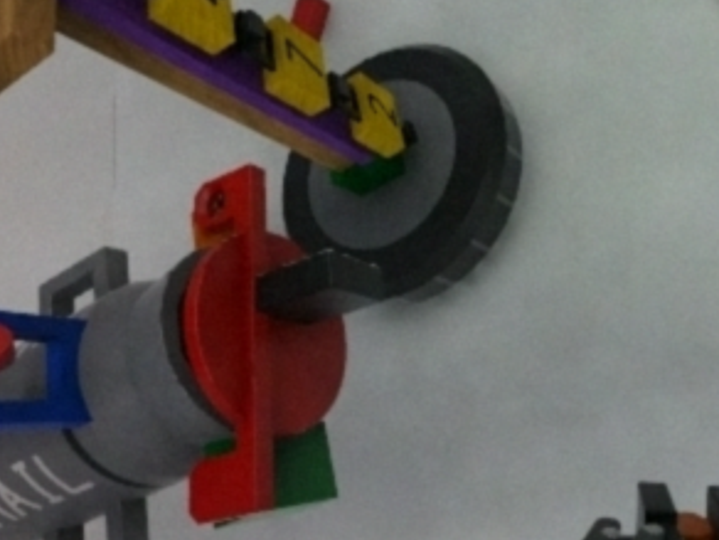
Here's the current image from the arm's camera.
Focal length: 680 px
Query: How much larger is the depth of the yellow number seven block near (294, 77) than that of the grey cylindrical container near (89, 380)? Use metres.
Result: 0.11
Query: Which one is more in the foreground, the surface at (299, 329) or the surface at (498, 247)?
Result: surface at (299, 329)
Query: Estimate the real-world distance between the yellow number seven block near (294, 77) and the surface at (570, 279). Use metres.
Result: 0.17
